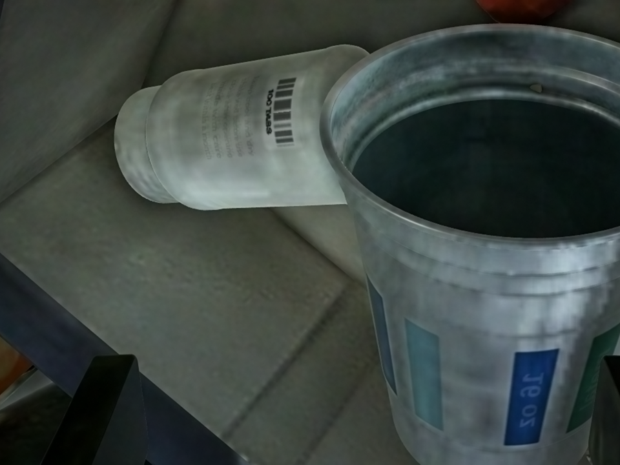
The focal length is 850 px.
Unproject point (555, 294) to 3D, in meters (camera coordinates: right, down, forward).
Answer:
(0.056, 0.014, 0.192)

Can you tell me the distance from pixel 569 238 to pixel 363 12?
14.1 centimetres

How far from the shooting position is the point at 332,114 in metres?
0.223

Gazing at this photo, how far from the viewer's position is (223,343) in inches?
12.87

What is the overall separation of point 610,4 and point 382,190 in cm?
8.5

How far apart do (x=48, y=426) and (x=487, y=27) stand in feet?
1.493

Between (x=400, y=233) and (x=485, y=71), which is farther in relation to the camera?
(x=485, y=71)

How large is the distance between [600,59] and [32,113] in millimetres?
186

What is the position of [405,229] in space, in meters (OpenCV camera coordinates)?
(0.021, -0.001, 0.191)

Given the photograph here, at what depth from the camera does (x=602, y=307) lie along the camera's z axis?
20.1cm

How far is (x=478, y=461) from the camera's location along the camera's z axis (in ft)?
0.828

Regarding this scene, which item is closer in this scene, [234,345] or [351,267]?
[234,345]

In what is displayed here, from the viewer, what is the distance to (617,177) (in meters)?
0.248

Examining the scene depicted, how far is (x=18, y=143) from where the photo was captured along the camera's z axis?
302 millimetres

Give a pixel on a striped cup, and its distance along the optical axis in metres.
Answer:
(434, 164), 0.270 metres

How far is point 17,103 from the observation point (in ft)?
0.924

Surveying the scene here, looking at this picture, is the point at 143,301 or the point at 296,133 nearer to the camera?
the point at 296,133

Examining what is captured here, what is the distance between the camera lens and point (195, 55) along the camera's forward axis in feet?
1.109
